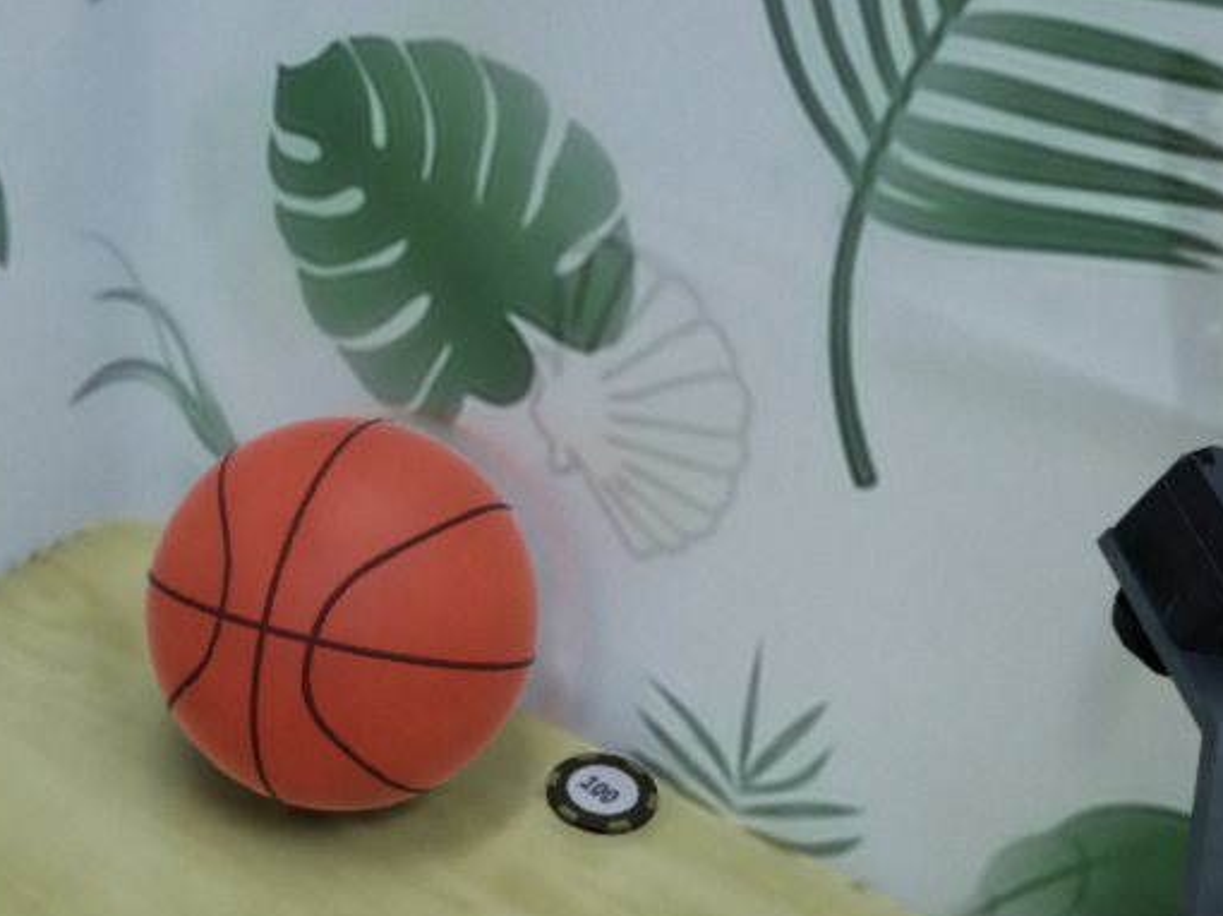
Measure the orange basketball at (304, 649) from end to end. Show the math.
Real size ≈ 12.6 cm
Edge pixels: (202, 752), (481, 473)
Size in pixels = √((481 - 202)² + (752 - 473)²) = 395 px
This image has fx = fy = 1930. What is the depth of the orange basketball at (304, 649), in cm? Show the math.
Depth = focal length × real size / size in pixels = 1930 × 12.6 / 395 = 61.6 cm
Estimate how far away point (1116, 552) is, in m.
0.309
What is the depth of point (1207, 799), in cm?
28.2
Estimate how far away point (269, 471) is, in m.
0.607
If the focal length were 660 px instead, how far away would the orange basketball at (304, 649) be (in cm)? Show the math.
Depth = focal length × real size / size in pixels = 660 × 12.6 / 395 = 21.1 cm
